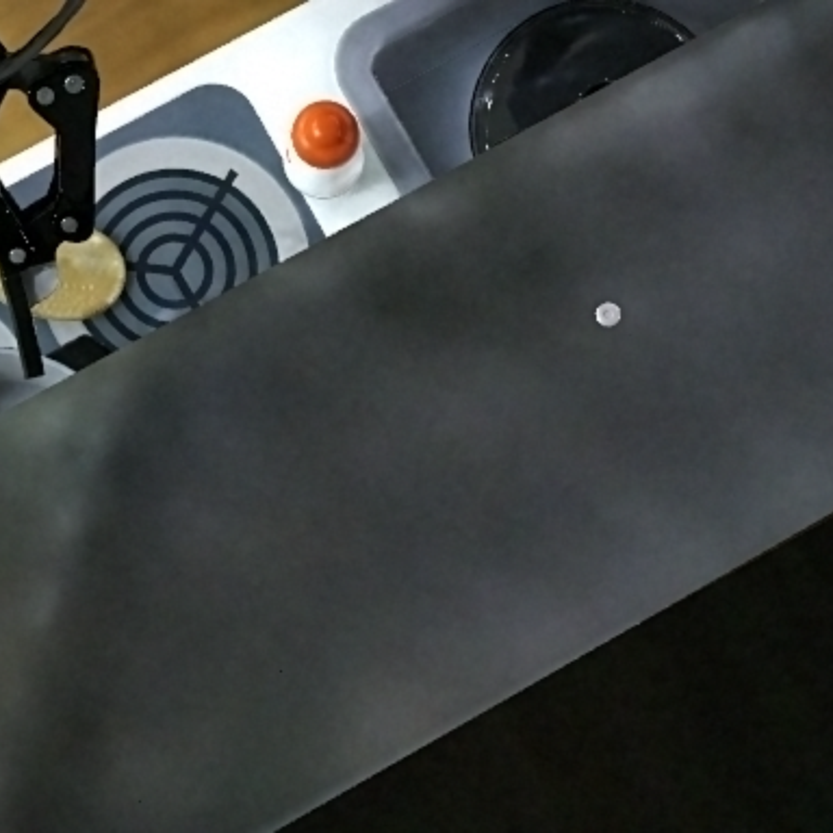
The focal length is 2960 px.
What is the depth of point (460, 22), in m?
1.322
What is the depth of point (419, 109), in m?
1.364
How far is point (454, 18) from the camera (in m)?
1.311
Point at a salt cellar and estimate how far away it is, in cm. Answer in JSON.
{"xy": [330, 129], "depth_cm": 122.6}
